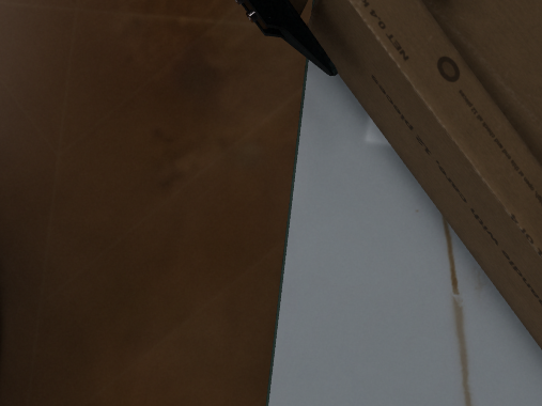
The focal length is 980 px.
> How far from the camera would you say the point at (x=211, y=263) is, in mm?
1263
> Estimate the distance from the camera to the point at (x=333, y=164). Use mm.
487
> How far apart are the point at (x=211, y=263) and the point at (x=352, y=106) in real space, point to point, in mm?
795
